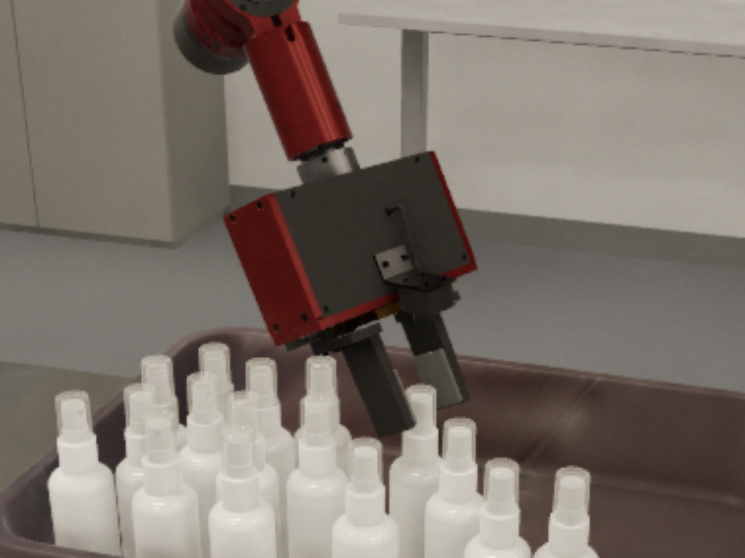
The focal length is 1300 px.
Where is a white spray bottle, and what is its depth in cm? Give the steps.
Location: (360, 555)
Edges: (332, 541), (398, 544)
Size in pixels = √((398 - 332)² + (544 - 541)²) = 66 px
Actual size ≈ 3.9 cm
Depth = focal length × actual size / size in pixels = 1300 × 3.9 / 66 = 76.8 cm
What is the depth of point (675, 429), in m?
1.021
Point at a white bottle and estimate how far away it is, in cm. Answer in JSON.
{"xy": [571, 555], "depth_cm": 73.6}
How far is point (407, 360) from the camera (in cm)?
105.2
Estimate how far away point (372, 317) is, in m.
0.800
